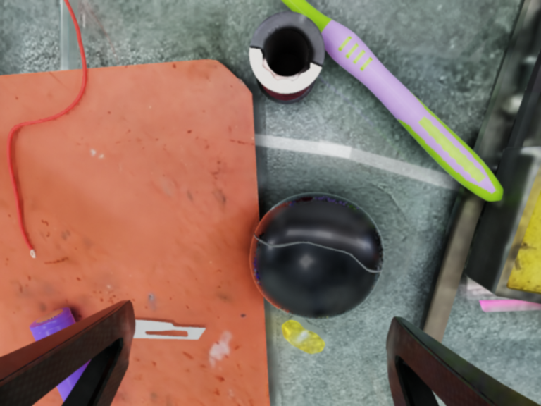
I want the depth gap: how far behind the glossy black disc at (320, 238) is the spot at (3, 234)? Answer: 3.2 cm
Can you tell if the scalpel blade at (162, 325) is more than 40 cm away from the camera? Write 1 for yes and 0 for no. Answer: 0
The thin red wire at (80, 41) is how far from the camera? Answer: 12.5 cm
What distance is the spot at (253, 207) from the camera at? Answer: 13.8 cm
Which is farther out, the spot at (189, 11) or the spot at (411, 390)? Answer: the spot at (189, 11)
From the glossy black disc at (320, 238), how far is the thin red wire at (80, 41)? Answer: 14.7 cm
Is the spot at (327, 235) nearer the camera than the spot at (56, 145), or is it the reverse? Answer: the spot at (327, 235)
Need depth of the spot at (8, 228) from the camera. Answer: 14.6 cm
